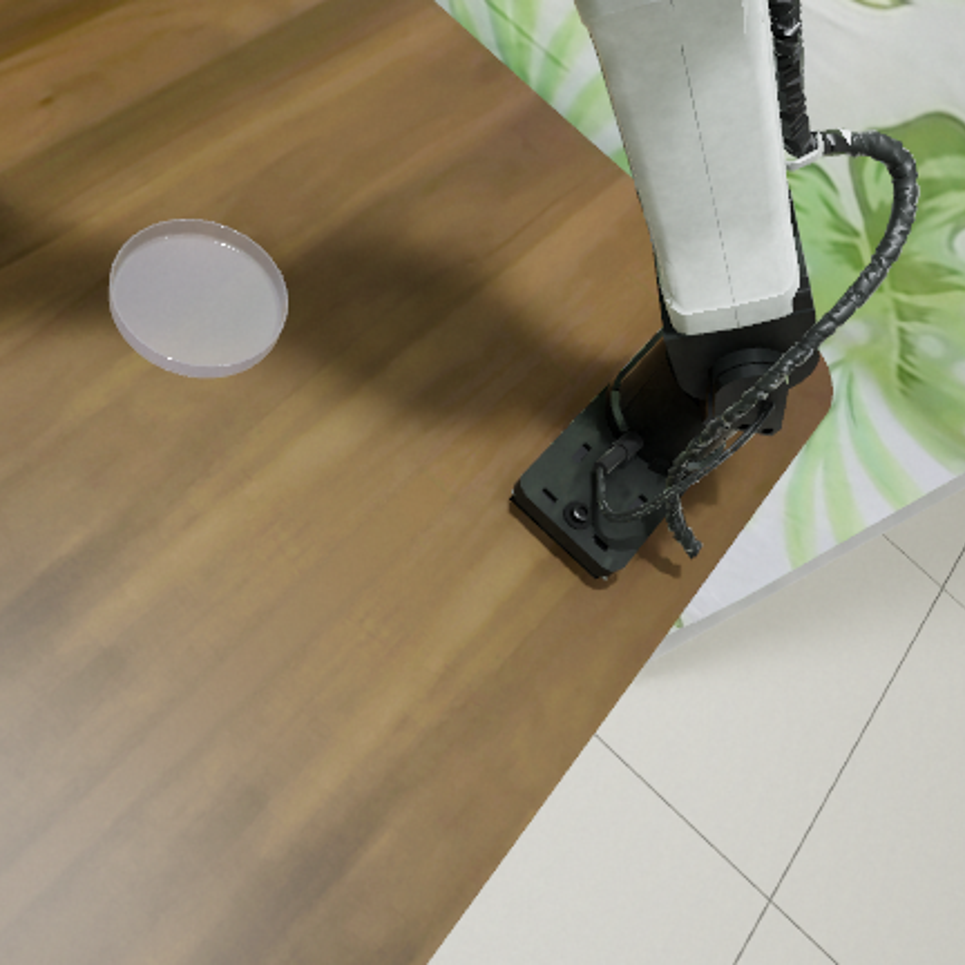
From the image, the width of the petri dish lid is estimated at four inches.
